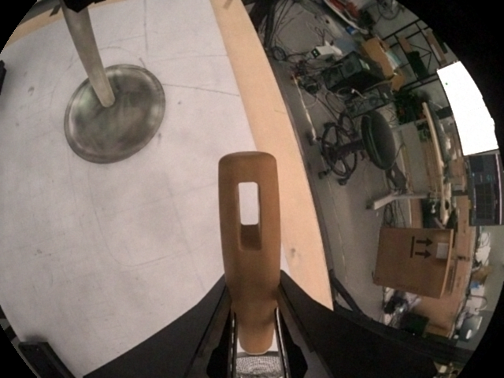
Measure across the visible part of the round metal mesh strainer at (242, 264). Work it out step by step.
Real size ≈ 2.1 cm
Edges: (223, 266), (280, 263)
Size in the image = sqrt((280 - 223)^2 + (266 - 263)^2) = 57 px
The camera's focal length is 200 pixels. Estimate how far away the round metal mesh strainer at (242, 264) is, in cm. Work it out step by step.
Depth = focal length * real size / size in the image = 200 * 2.1 / 57 = 7.4 cm
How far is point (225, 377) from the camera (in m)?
0.052
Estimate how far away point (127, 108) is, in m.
0.189
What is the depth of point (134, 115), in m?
0.194
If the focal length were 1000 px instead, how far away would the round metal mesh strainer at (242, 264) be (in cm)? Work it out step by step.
Depth = focal length * real size / size in the image = 1000 * 2.1 / 57 = 36.8 cm
